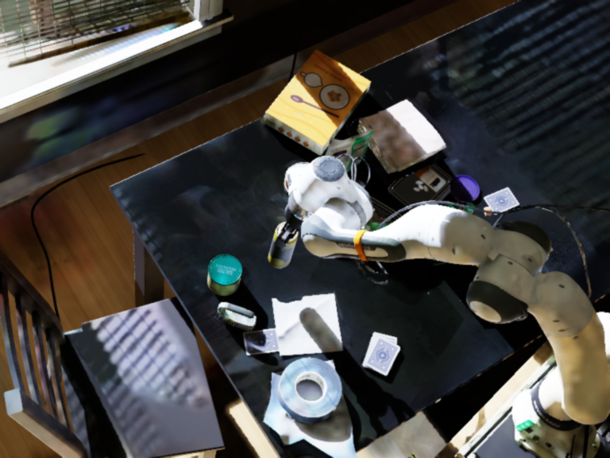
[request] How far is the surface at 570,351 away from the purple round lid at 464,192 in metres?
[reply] approximately 0.88 m
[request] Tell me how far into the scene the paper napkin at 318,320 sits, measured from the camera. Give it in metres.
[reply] approximately 2.47 m
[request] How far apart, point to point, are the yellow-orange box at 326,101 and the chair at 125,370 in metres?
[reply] approximately 0.95 m
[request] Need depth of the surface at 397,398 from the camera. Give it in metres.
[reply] approximately 2.40 m
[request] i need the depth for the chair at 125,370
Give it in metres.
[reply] approximately 2.64 m
